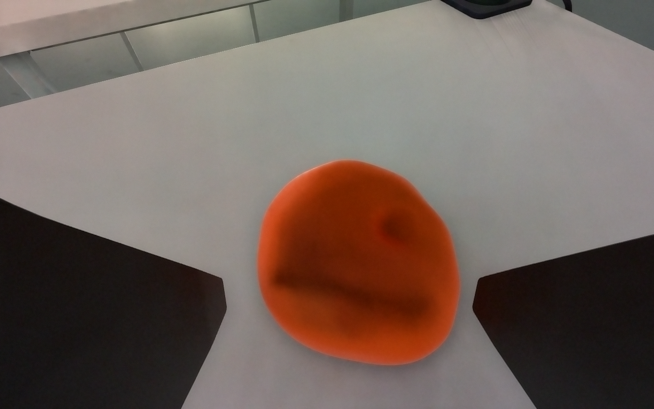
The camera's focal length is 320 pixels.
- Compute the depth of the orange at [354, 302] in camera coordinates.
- It's roughly 8.7 centimeters from the lens.
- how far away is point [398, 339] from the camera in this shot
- I'd estimate 9.0 centimeters.
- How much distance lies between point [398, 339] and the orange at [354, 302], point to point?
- About 1.7 centimeters.
